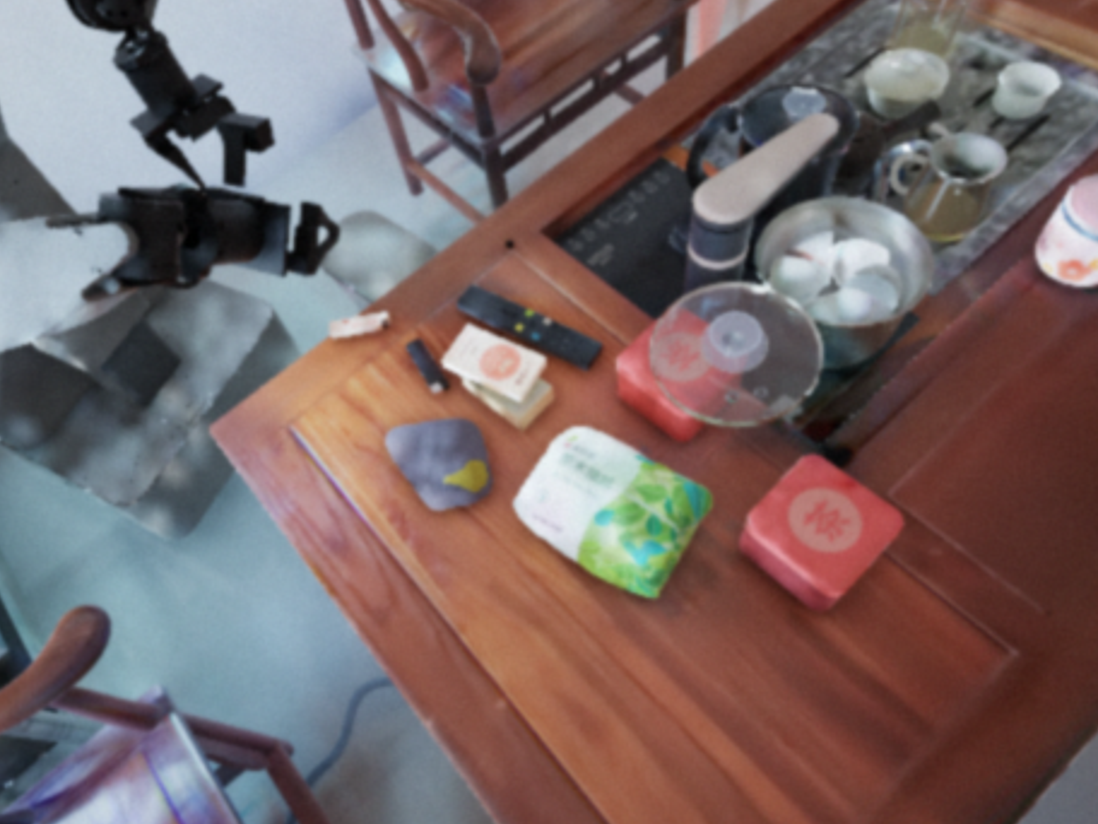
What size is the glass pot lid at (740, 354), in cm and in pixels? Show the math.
Physical size ≈ 15.5 cm
Endpoints: (650, 354), (822, 354)
Size in the image = 822 - 650 = 172 px
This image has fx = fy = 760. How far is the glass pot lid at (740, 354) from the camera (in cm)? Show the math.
Distance from the camera = focal length · physical size / size in the image = 760 · 15.5 / 172 = 68.5 cm
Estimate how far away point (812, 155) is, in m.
0.714
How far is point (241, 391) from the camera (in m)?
1.549
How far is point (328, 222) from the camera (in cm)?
75.6
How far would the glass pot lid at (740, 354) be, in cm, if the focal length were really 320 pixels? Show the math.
Distance from the camera = focal length · physical size / size in the image = 320 · 15.5 / 172 = 28.8 cm
